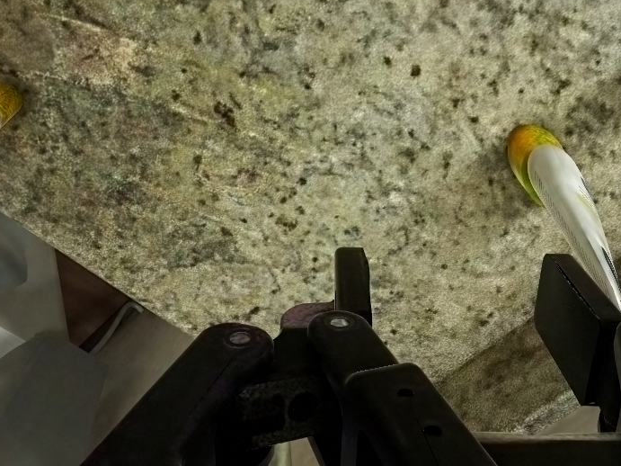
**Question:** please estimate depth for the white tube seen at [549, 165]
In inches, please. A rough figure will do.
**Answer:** 13

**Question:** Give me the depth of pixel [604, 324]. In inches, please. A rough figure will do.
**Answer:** 5

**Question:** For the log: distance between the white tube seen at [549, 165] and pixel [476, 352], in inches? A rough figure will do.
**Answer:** 8

